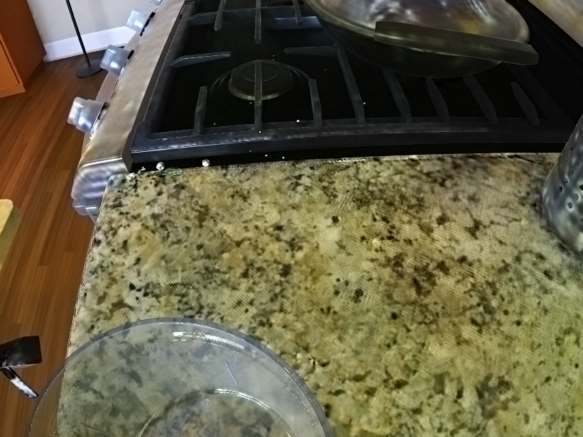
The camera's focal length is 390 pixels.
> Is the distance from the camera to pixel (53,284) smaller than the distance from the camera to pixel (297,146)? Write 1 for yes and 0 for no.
0
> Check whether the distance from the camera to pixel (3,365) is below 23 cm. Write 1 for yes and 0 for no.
0
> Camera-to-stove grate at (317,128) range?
36.3 cm
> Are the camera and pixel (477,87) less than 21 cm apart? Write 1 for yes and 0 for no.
0
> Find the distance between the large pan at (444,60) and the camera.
33.4 cm
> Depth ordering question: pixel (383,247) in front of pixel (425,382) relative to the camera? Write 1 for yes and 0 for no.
0
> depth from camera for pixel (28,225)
148.1 cm
